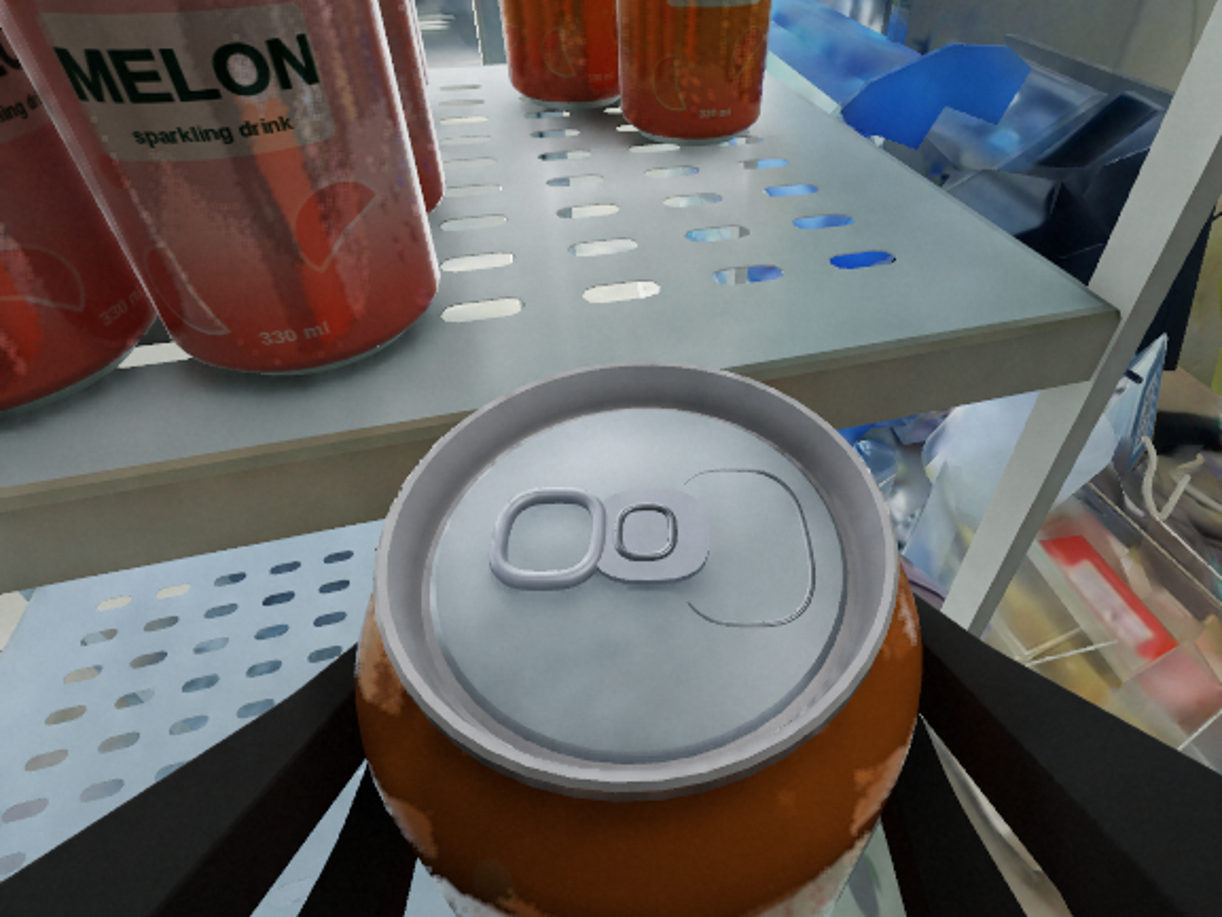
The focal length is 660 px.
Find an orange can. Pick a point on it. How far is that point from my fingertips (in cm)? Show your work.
Where the fingertips would meet: at (646, 596), depth: about 11.2 cm
Orange can: at (695, 663), depth: about 6.2 cm
Ahead = object depth - fingertip depth = 6.2 - 11.2 = -5.0 cm
Right of the fingertips: about 0.7 cm
Down from the fingertips: about -1.1 cm
Straight-line distance = sqrt(ahead^2 + right^2 + down^2) = sqrt((-5.0)^2 + 0.7^2 + (-1.1)^2) = 5.2 cm
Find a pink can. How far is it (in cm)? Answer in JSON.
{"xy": [202, 128], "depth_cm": 11.9}
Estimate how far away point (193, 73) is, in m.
0.11
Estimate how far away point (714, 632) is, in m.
0.07
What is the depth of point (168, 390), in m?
0.16
